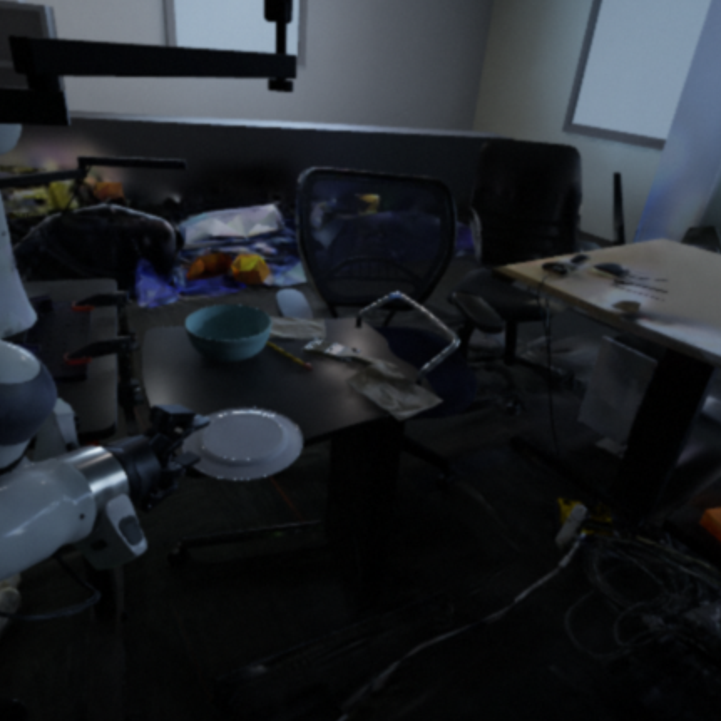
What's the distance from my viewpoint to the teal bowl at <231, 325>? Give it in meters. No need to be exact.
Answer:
1.2
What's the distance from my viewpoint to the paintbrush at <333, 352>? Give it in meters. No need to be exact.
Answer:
1.2
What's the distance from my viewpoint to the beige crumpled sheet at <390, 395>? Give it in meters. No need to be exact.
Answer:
1.1
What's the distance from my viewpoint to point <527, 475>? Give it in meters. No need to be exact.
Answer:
2.0
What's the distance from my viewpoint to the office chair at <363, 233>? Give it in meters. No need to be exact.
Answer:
1.9
